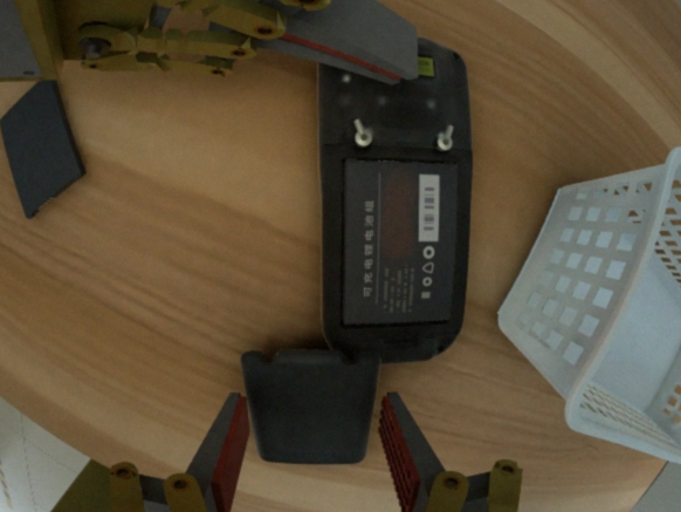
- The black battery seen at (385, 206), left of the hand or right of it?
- right
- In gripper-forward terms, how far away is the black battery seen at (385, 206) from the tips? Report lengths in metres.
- ~0.011 metres
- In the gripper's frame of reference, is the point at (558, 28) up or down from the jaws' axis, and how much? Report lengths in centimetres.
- 21.6 centimetres up
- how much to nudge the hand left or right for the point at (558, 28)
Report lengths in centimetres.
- 16.0 centimetres to the right
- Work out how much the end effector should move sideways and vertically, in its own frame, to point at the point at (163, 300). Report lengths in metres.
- 0.080 metres to the left, 0.045 metres up
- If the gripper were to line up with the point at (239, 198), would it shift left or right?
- left
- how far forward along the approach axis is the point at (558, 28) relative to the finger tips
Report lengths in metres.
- ~0.030 metres
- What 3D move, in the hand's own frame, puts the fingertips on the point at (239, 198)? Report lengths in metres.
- 0.036 metres to the left, 0.097 metres up, 0.029 metres forward
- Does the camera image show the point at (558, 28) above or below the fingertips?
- above
